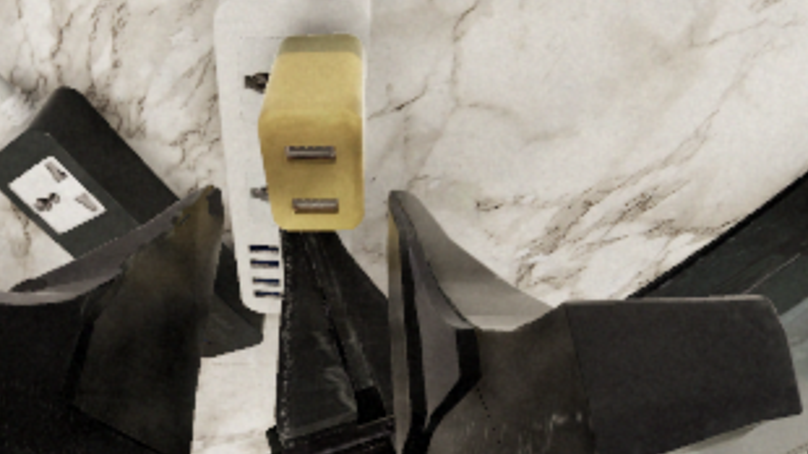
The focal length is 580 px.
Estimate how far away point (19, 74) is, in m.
0.21
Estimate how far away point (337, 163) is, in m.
0.15
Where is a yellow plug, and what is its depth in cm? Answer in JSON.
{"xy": [321, 97], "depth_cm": 14.2}
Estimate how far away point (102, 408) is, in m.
0.08
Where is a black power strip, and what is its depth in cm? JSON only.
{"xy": [40, 178], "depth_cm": 21.1}
